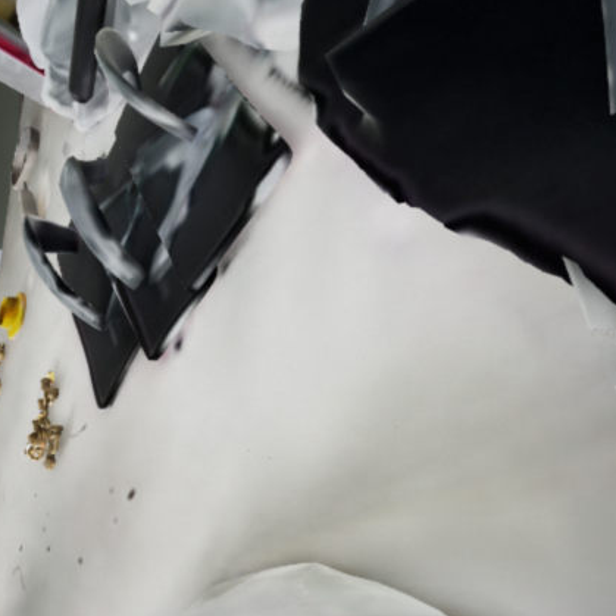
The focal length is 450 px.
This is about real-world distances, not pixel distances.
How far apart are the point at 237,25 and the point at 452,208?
0.199 metres

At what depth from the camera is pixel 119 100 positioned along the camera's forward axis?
455 mm

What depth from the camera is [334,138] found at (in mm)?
228

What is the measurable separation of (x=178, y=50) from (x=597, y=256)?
0.332 m

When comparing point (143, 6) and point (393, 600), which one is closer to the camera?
point (393, 600)

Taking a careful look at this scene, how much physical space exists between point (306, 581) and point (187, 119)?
292 millimetres

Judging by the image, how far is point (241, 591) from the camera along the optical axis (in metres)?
0.153

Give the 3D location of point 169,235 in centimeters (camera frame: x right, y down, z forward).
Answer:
(-8.8, -3.8, 30.1)

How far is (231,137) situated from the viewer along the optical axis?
0.937 ft

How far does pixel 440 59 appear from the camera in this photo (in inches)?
6.20

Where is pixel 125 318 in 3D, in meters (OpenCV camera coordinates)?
(-0.132, 0.014, 0.329)

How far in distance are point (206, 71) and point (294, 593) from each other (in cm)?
31.3

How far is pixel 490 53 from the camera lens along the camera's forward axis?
0.152 m

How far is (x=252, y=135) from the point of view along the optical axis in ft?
0.888

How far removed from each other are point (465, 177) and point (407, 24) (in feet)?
0.154

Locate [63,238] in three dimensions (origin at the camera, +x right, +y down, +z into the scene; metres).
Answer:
(-0.208, -0.049, 0.405)

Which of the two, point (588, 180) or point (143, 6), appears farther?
point (143, 6)

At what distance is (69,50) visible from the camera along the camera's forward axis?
460mm

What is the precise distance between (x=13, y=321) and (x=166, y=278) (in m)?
0.350

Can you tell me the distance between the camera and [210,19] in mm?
302
